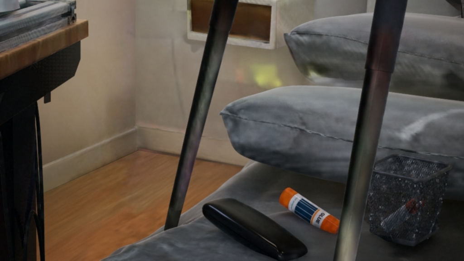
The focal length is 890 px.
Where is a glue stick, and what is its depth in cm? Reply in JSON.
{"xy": [289, 200], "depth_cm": 129.2}
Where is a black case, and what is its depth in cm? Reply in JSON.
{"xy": [277, 242], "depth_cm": 116.8}
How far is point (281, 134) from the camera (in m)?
1.374
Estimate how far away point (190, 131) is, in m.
1.292
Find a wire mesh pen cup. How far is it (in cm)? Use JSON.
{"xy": [411, 240], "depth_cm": 121.1}
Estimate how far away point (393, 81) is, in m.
1.581
